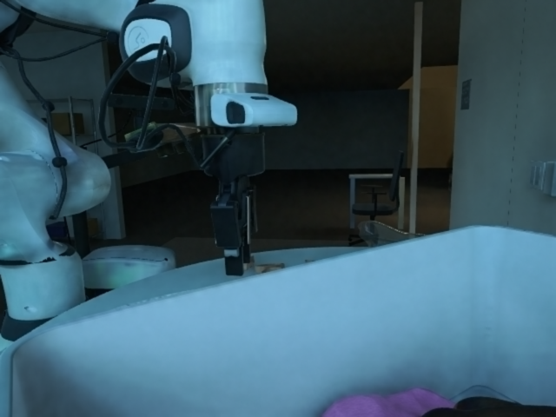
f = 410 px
**Question:** I'm trying to figure out if the spot at (207, 21) or the spot at (406, 271) is closer to the camera. Which?
**Answer:** spot at (406, 271)

**Question:** closest to cam between the spot at (159, 328) and the spot at (502, 186)?
**Answer:** spot at (159, 328)

**Question:** How far does the camera sit from the spot at (548, 206) in cm? Just the number.
**Answer:** 152.7

**Question:** How far is it from the spot at (5, 28) over to the spot at (548, 206) in cm? Just the number.
**Answer:** 171.7

**Question:** i need the depth for the spot at (46, 317)
I need it in cm. Just the number.
**Answer:** 61.5

**Question:** Range to the spot at (5, 28) in cm? Just the number.
**Answer:** 67.7

